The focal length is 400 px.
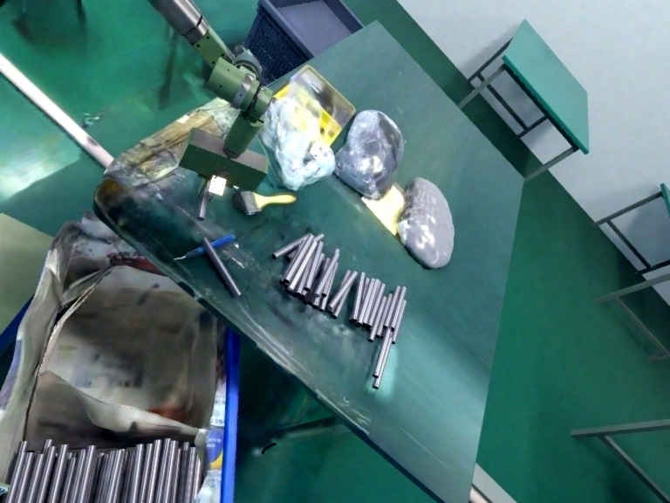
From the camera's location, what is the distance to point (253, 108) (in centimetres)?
64.6

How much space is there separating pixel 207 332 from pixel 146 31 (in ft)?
6.004

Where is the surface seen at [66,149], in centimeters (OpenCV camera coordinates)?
(-107.9, -40.9, 159.4)

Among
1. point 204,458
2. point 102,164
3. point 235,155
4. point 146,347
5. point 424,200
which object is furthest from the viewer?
point 102,164

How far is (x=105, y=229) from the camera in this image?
3.040 feet

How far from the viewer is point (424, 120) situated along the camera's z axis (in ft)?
5.589

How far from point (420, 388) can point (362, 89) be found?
1.100 meters

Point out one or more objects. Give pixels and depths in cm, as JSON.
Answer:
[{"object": "plastic bag", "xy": [290, 146], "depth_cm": 103.6}, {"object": "grey cylinder", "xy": [211, 249], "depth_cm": 82.6}]

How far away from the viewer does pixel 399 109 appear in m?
1.620

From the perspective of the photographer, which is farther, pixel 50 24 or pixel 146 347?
pixel 50 24

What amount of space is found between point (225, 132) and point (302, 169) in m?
0.218

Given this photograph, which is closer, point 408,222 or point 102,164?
point 408,222

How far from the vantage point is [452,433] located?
1.011 meters

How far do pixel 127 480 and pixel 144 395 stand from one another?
12.23 inches

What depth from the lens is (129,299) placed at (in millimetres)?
1084

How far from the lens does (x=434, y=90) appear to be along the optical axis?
1.906 m

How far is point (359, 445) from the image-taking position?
1.749 metres

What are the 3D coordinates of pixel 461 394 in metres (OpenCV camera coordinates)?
(0.350, 0.394, 1.094)
